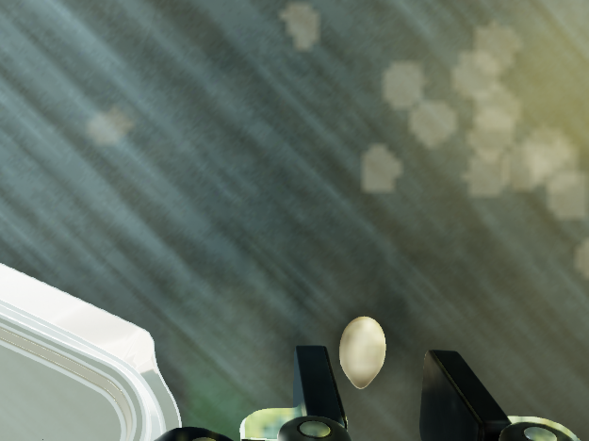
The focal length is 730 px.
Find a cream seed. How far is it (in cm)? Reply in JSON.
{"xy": [365, 351], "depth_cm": 18.0}
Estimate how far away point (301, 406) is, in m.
0.144
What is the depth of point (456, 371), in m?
0.149
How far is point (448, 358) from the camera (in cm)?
15.6
